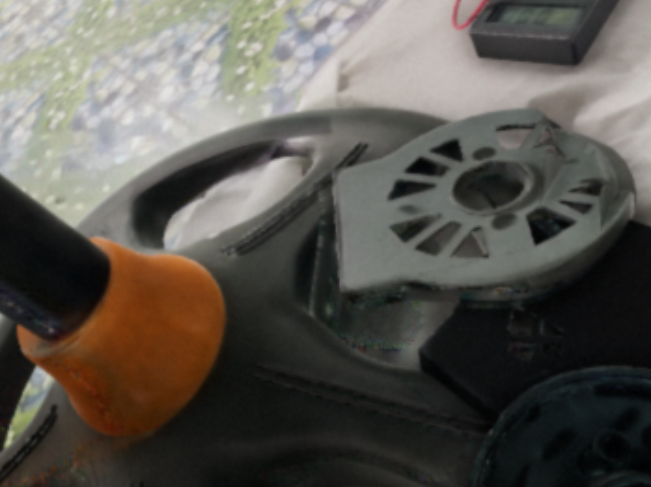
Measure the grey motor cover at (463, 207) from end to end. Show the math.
Actual size ≈ 14.2 cm
Edges: (335, 216), (636, 195)
Apparent size = √((636 - 335)² + (216 - 195)²) = 302 px
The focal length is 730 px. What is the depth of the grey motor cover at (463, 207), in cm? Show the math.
Distance from the camera = focal length × actual size / apparent size = 730 × 14.2 / 302 = 34.3 cm
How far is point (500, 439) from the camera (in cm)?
28.4
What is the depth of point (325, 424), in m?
0.32
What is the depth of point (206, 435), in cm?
32.6
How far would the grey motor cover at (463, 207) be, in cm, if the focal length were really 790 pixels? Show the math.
Distance from the camera = focal length × actual size / apparent size = 790 × 14.2 / 302 = 37.1 cm
